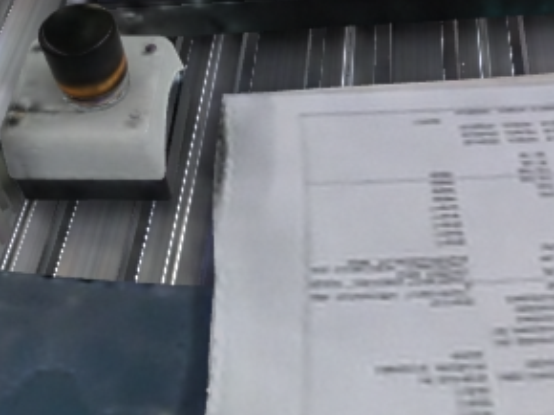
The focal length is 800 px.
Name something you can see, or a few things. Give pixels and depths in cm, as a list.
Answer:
- stop switch box (98,129): 37.6 cm

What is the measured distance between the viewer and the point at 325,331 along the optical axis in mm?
355

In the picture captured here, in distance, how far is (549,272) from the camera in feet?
1.203

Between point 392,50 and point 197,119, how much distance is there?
0.400ft

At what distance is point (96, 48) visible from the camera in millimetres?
352

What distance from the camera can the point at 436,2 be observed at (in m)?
0.462

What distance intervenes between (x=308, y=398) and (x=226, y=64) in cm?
21.2

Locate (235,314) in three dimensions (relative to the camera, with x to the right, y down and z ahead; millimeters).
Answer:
(-18, 47, 358)

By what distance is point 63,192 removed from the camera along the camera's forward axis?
0.410 meters

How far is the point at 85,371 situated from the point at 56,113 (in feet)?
0.394

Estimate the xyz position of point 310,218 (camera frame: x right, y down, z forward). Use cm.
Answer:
(1.6, 0.5, 39.1)

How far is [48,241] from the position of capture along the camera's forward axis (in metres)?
0.407

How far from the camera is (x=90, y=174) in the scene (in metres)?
0.395

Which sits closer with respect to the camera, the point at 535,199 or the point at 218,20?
the point at 535,199

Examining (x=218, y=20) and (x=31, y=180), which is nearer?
(x=31, y=180)

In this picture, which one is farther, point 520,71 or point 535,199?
point 520,71

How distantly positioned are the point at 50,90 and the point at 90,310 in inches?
4.25

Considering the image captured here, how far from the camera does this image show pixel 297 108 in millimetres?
434
